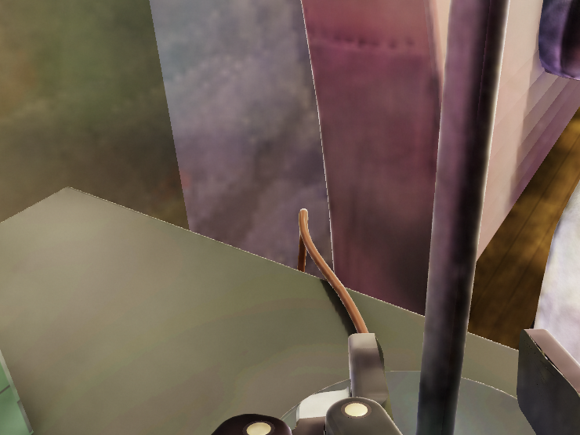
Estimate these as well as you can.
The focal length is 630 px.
Query: Looking at this photo, would you say the spot at x=563, y=196 is nearer to the camera than the lamp cord at pixel x=360, y=325? Yes or no?
Result: No.
Query: How far apart, point to point, are the spot at x=563, y=196 and the lamp cord at pixel x=360, y=325?
Result: Approx. 1505mm.
Query: Report the depth value at the spot at x=545, y=112.
Result: Approx. 676mm.
Query: From the spot at x=545, y=112, how far is the spot at x=105, y=208?
Result: Approx. 489mm.
Query: how about the spot at x=105, y=208, is it farther than 290mm from the camera
Yes or no?
Result: Yes.
Query: i need the depth for the spot at x=284, y=402
Result: Approx. 261mm.
